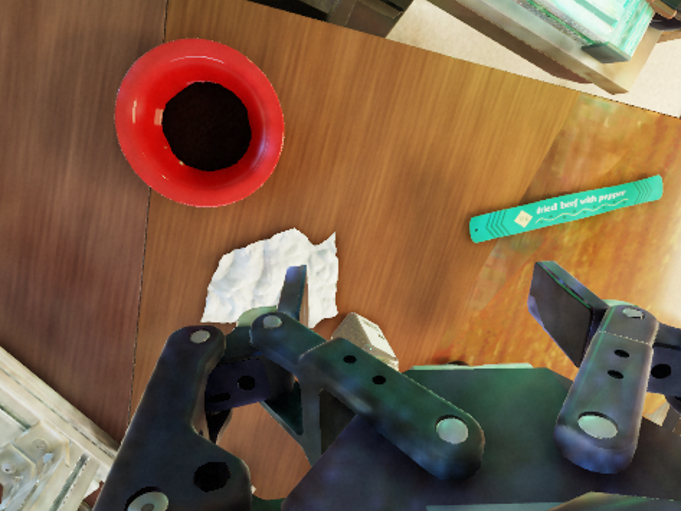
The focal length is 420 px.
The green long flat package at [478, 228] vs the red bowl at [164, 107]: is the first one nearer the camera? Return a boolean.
False

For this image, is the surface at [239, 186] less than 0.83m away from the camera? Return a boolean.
True

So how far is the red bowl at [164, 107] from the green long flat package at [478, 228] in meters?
0.364m.

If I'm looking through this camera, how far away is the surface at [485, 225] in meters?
0.493m.

